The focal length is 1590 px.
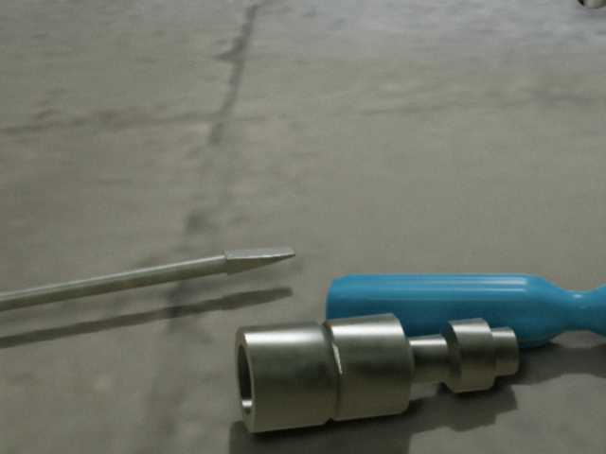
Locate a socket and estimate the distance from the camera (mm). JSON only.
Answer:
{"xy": [360, 382], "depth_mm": 381}

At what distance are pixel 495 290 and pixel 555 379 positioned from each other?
0.027 meters

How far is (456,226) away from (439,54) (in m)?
0.146

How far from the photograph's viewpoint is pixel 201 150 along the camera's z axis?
0.550 meters

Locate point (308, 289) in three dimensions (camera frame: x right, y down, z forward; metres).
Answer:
(0.001, 0.018, 0.456)

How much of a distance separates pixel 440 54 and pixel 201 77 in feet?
0.304

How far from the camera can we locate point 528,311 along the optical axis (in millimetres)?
407

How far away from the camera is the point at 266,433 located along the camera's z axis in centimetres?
39.3

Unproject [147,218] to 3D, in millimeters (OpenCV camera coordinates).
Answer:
(-49, -3, 505)

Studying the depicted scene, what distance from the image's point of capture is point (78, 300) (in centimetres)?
46.1

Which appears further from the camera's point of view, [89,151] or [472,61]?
[472,61]

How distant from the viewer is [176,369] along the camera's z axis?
423mm

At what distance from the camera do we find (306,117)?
1.865 feet

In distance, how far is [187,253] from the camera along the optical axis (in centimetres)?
48.2

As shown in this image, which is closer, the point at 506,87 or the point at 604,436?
the point at 604,436

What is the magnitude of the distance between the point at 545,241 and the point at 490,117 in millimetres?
95

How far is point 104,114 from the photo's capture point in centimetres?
58.6

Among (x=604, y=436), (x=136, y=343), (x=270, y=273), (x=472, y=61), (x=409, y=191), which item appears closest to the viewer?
(x=604, y=436)
